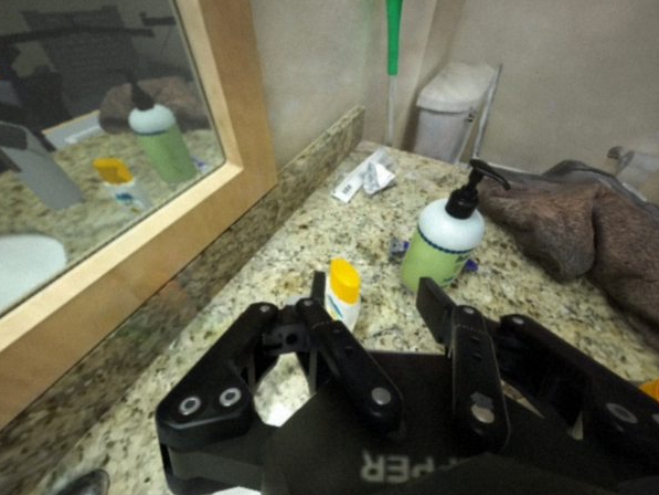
<question>Please verify whether the lens is less than 200 cm from the toilet lid at <491, 88>. Answer yes or no.</question>
<answer>Yes</answer>
<question>What's the length of the vector from the crumpled silver wrapper at <375, 183> to the toilet tank at <447, 92>, in centimeters? Round it. Number only.</question>
<answer>68</answer>
<question>How far does the camera sit from the soap bottle at <449, 235>, in centimeters? Round it. Number only.</question>
<answer>26</answer>
